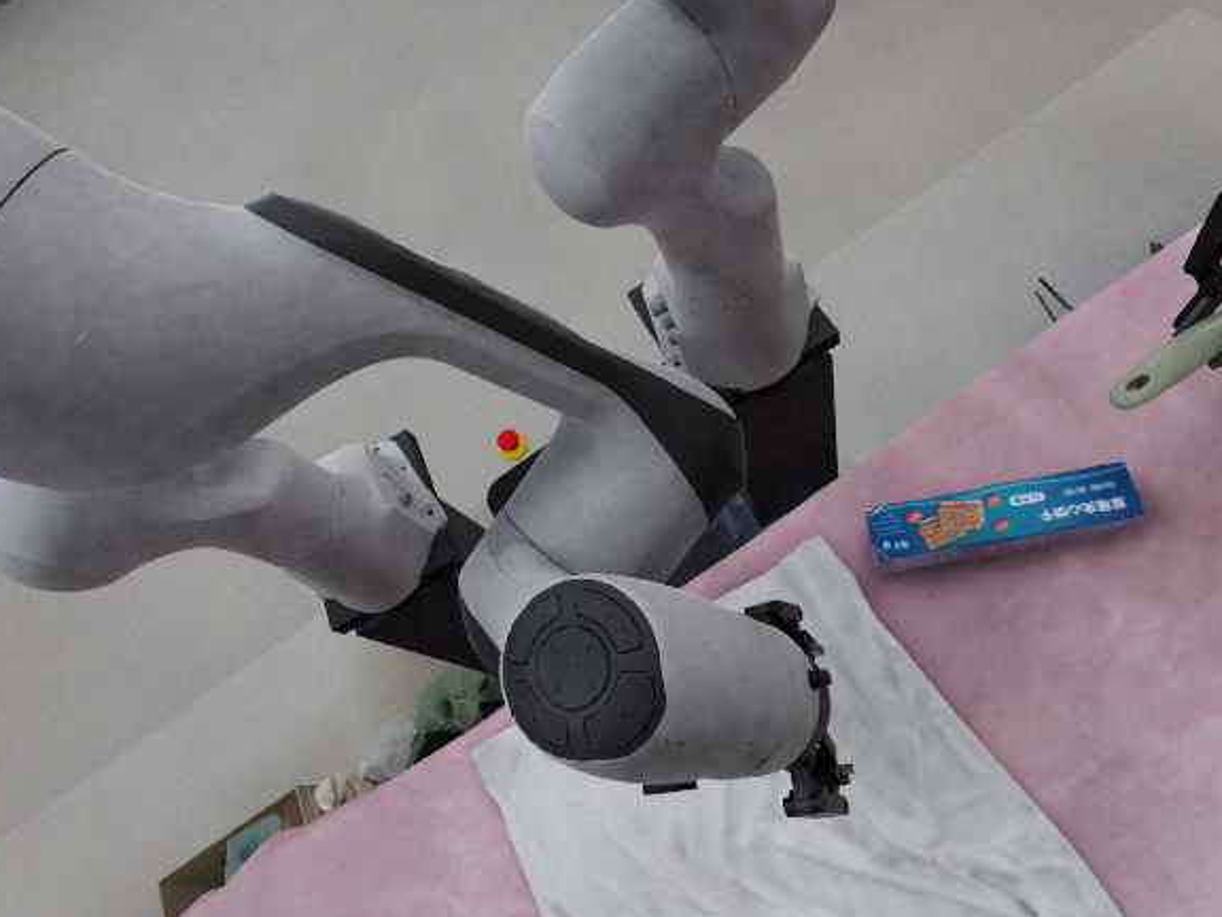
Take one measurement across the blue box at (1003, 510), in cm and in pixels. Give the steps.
Physical size ≈ 6.2 cm
Edges: (999, 484), (1011, 551)
Size in the image = √((1011 - 999)² + (551 - 484)²) = 68 px
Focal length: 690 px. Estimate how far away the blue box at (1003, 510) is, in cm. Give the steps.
Depth = focal length × physical size / size in the image = 690 × 6.2 / 68 = 62.9 cm
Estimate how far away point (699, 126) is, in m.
0.460
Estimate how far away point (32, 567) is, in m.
0.472
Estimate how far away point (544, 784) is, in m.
0.680
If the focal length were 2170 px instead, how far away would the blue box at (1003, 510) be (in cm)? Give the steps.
Depth = focal length × physical size / size in the image = 2170 × 6.2 / 68 = 197.9 cm
